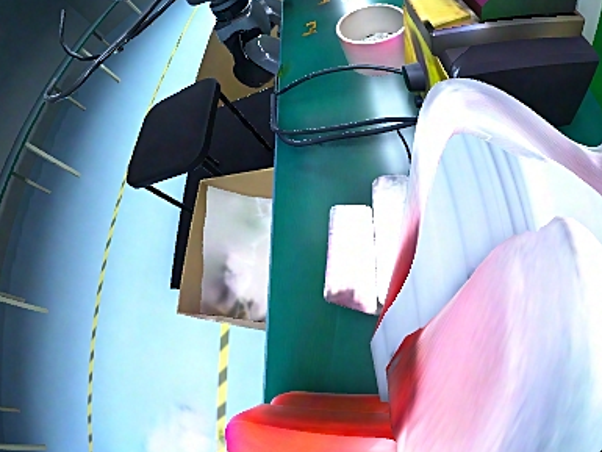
depth to the small white block seen at (351, 224) - 20 cm
depth to the spot at (283, 64) - 36 cm
depth to the stool seen at (186, 113) - 86 cm
depth to the spot at (493, 279) - 9 cm
depth to the plastic bag seen at (454, 226) - 12 cm
depth to the spot at (313, 263) - 25 cm
Euclidean the small white block seen at (351, 224)–the stool seen at (186, 113) - 86 cm
the spot at (577, 290) camera distance - 6 cm
